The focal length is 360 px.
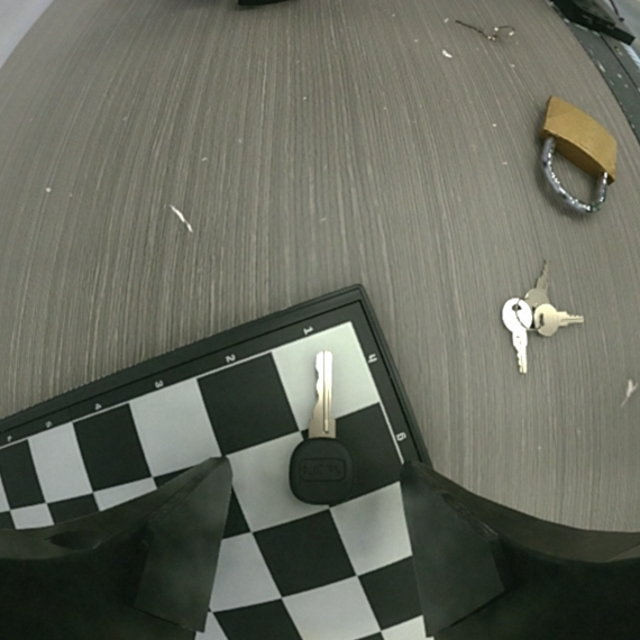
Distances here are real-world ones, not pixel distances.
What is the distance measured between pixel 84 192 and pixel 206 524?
8.61 inches

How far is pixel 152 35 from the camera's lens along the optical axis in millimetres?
236

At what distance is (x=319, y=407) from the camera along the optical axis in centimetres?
14.2

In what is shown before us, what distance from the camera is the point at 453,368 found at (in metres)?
0.171

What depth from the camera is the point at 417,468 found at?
0.341 feet

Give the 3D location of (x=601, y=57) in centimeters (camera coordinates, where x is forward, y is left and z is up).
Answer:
(24.4, -31.8, 30.1)

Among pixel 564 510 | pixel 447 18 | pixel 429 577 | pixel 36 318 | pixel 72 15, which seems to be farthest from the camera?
pixel 72 15

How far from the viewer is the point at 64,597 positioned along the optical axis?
0.030 meters

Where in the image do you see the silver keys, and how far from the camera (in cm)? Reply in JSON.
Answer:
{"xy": [521, 318], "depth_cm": 17.3}

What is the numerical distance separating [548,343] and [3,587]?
224 millimetres

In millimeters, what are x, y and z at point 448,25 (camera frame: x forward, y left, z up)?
(237, -116, 267)

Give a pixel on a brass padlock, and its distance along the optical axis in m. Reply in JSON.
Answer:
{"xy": [570, 134], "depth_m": 0.188}

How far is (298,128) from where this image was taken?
203mm

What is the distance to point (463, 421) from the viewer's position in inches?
6.50

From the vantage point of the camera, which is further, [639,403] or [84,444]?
[639,403]

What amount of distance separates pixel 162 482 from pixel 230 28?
1.096 ft

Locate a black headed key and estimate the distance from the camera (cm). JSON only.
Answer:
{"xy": [318, 457], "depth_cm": 13.6}

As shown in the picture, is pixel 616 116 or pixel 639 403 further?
pixel 616 116

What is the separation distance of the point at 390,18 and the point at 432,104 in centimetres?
12.1

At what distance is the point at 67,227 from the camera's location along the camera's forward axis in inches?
7.48
